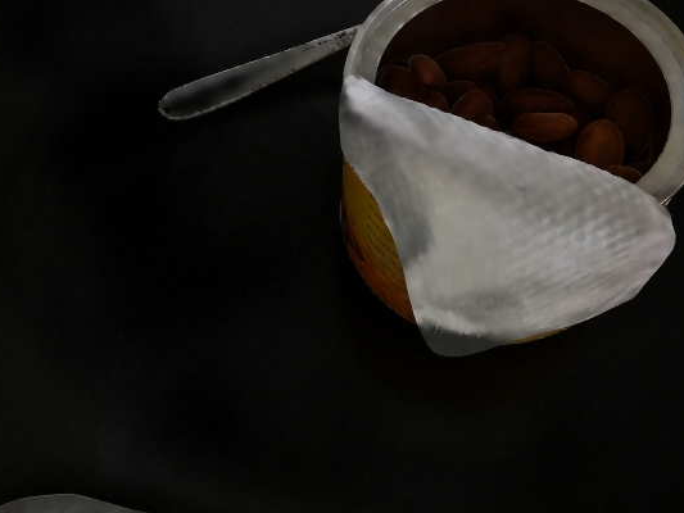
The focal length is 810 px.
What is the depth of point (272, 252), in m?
0.245
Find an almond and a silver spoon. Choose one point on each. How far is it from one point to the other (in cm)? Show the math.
Almond: pixel (537, 104), depth ≈ 21.9 cm
Silver spoon: pixel (199, 100), depth ≈ 27.0 cm
Difference in the image plane ≈ 9.7 cm
Depth difference = 27.0 - 21.9 = 5.1 cm
Distance = √(difference in the image plane² + depth difference²) = √(9.7² + 5.1²) = 11.0 cm
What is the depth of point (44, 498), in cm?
20.0
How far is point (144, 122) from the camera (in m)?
0.271
